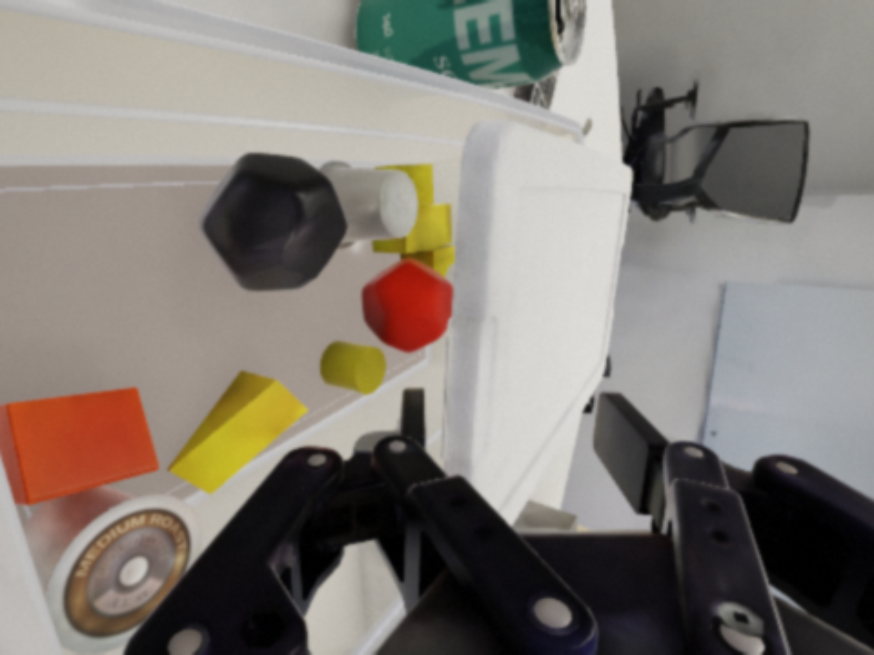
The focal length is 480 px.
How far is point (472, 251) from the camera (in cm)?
17.2
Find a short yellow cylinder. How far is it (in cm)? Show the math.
Position in the image: (341, 368)
Endpoints: (320, 358), (383, 374)
Size in pixels = sqrt((383 - 320)^2 + (374 - 358)^2) = 65 px
True size: about 4.0 cm
Distance = focal length * true size / size in pixels = 480 * 4.0 / 65 = 29.5 cm
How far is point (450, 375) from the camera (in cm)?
18.6
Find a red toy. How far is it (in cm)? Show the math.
Position in the image: (401, 306)
Endpoints: (377, 337), (440, 274)
Size in pixels = sqrt((440 - 377)^2 + (337 - 274)^2) = 89 px
True size: about 5.7 cm
Distance = focal length * true size / size in pixels = 480 * 5.7 / 89 = 30.7 cm
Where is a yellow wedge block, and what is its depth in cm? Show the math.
Position in the image: (204, 468)
Endpoints: (184, 480), (281, 384)
Size in pixels = sqrt((281 - 184)^2 + (480 - 384)^2) = 136 px
True size: about 6.3 cm
Distance = focal length * true size / size in pixels = 480 * 6.3 / 136 = 22.2 cm
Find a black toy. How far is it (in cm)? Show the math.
Position in the image: (261, 210)
Endpoints: (235, 280), (311, 165)
Size in pixels = sqrt((311 - 235)^2 + (280 - 165)^2) = 138 px
True size: about 5.9 cm
Distance = focal length * true size / size in pixels = 480 * 5.9 / 138 = 20.5 cm
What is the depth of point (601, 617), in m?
0.072
